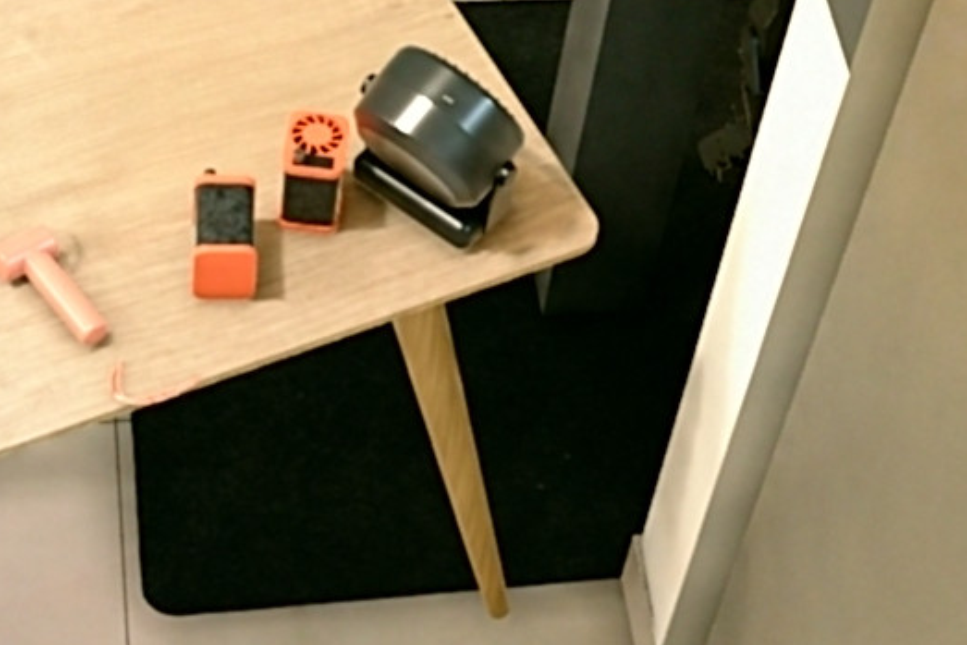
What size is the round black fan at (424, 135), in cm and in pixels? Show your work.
True span: about 17.8 cm
Edge pixels: (360, 92), (512, 195)
Apparent span = sqrt((512 - 360)^2 + (195 - 92)^2) = 184 px
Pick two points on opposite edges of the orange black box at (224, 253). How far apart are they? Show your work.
True span: about 11.5 cm
Edge pixels: (224, 176), (224, 298)
Apparent span = 298 - 176 = 122 px
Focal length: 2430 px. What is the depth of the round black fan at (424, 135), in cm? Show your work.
Depth = focal length * true span / apparent span = 2430 * 17.8 / 184 = 235.1 cm
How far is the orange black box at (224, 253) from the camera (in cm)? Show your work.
Depth = focal length * true span / apparent span = 2430 * 11.5 / 122 = 229.1 cm
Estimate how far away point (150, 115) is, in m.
2.41
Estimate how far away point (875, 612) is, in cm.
221.4
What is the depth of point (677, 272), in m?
3.35
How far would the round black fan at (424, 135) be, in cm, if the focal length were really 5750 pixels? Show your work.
Depth = focal length * true span / apparent span = 5750 * 17.8 / 184 = 556.2 cm
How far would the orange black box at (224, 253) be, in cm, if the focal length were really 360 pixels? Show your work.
Depth = focal length * true span / apparent span = 360 * 11.5 / 122 = 33.9 cm
